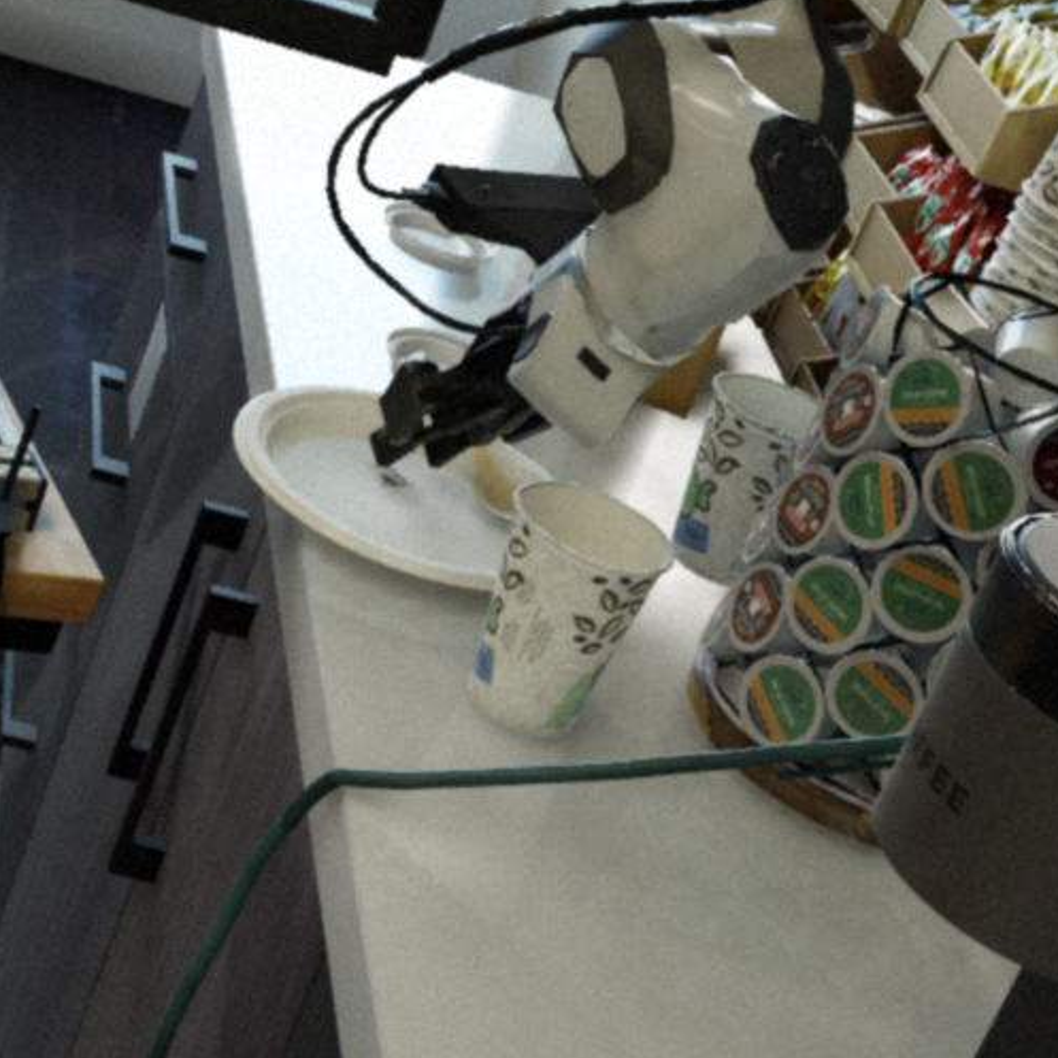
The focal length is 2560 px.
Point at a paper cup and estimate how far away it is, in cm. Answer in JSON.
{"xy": [531, 648], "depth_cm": 133.0}
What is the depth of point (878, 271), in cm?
177.8
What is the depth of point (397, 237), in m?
1.96
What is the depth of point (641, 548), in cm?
136.6
